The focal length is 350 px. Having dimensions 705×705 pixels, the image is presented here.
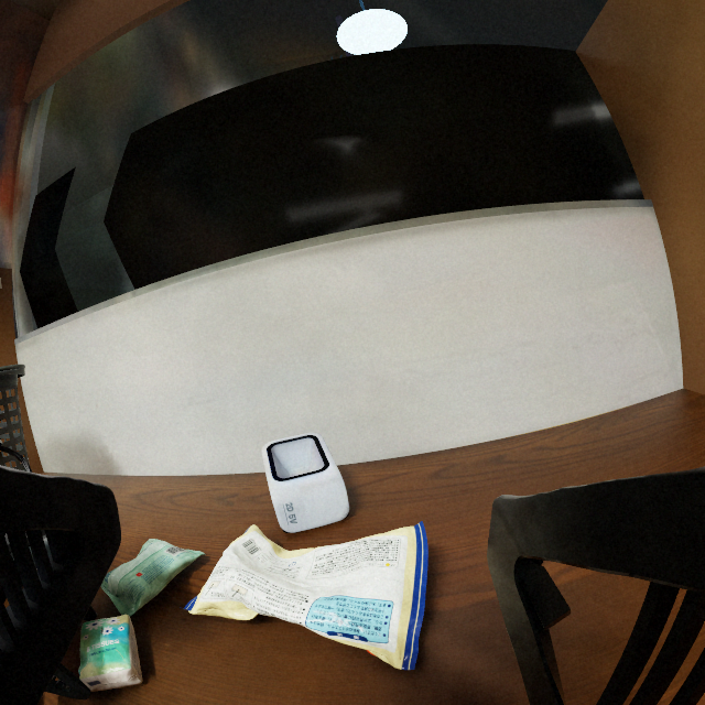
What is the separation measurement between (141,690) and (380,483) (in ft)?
1.328

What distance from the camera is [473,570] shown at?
262mm

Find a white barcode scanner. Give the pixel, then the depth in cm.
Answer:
(293,461), 47.0 cm

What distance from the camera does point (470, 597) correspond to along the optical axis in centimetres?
22.8

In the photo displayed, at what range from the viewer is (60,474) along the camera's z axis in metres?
0.677

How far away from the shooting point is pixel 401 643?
7.07 inches

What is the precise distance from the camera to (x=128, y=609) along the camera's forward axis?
0.222 meters

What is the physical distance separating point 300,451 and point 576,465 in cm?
38.1

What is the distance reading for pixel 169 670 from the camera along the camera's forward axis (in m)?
0.169

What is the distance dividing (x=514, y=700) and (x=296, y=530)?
1.005 feet

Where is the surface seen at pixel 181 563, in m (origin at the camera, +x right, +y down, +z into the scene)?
(-0.181, 0.223, 0.298)

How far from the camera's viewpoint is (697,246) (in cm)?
38.7

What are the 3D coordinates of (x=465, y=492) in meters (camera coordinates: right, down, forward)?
(0.142, 0.177, 0.407)

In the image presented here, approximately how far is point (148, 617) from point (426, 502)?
0.343 metres

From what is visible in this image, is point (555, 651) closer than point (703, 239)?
Yes

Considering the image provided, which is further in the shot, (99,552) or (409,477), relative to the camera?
(409,477)

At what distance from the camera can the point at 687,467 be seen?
0.900 feet

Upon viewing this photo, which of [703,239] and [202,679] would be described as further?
[703,239]
